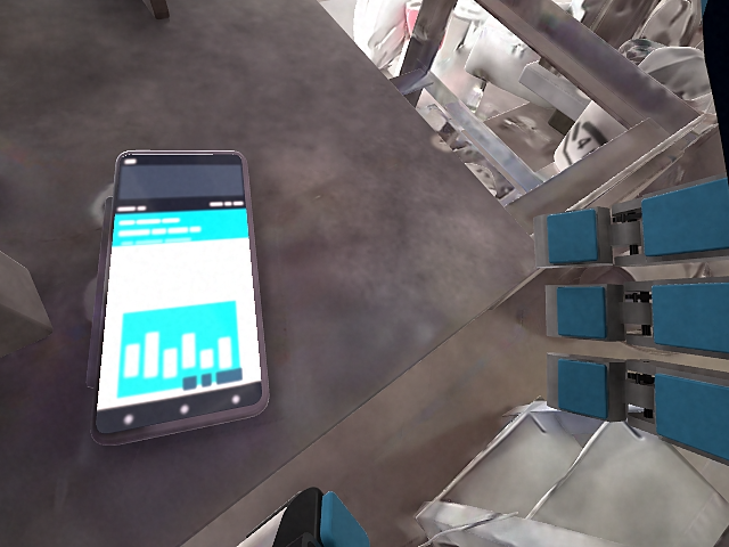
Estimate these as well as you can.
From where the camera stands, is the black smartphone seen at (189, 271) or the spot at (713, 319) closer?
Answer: The spot at (713, 319)
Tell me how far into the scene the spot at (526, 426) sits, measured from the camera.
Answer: Around 0.844 m
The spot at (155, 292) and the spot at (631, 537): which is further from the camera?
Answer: The spot at (631, 537)
